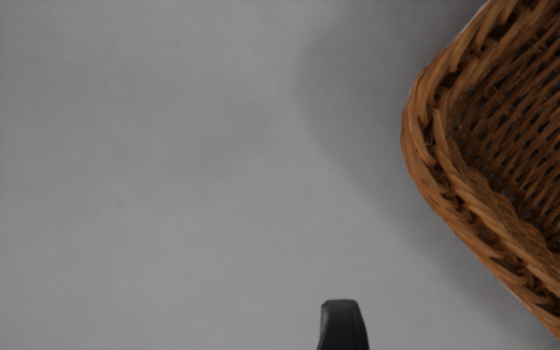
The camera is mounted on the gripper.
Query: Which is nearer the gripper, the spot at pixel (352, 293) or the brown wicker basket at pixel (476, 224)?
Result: The brown wicker basket
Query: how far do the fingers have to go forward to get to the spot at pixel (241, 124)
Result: 14.8 cm
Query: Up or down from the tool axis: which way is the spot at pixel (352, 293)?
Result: Down
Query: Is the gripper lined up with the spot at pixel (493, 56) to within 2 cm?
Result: No
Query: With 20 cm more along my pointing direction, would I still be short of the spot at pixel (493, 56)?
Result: No
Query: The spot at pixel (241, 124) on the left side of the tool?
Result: Yes
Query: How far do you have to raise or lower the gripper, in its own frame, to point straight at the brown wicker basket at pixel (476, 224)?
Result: Down 2.0 cm
